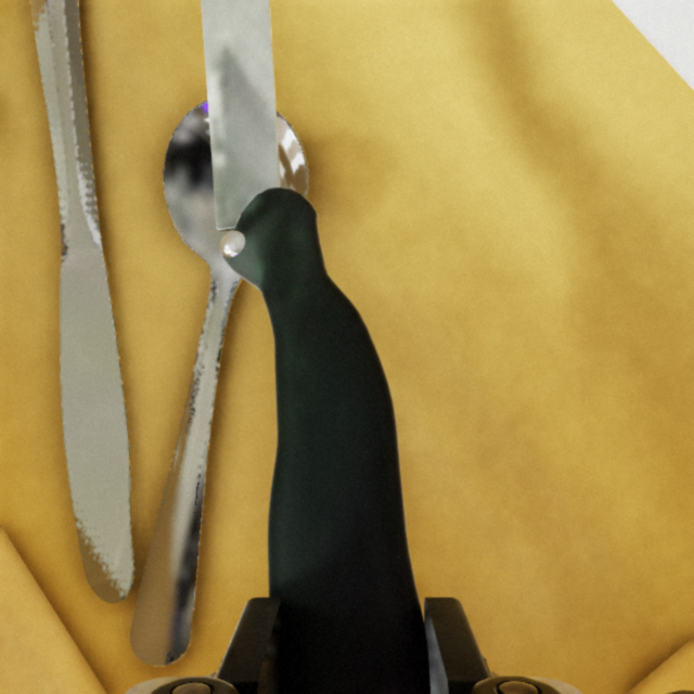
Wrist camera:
Operator: Which way should you move, and how far in each direction, so you point directly at the table knife at [84, 342] (mm)? Number only. Count left and up as positive.
Robot: (75, 58)
Operator: Along the gripper's forward direction, how far do the fingertips have left to the table knife at [84, 342] (mm)? Number only.
Robot: 78
Operator: In order to align with the spoon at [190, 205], should the arm translate left or right?
Robot: left
Operator: What is the depth gap between the gripper fingertips and the spoon, along the approach direction only (mm)? Number only.
Robot: 85
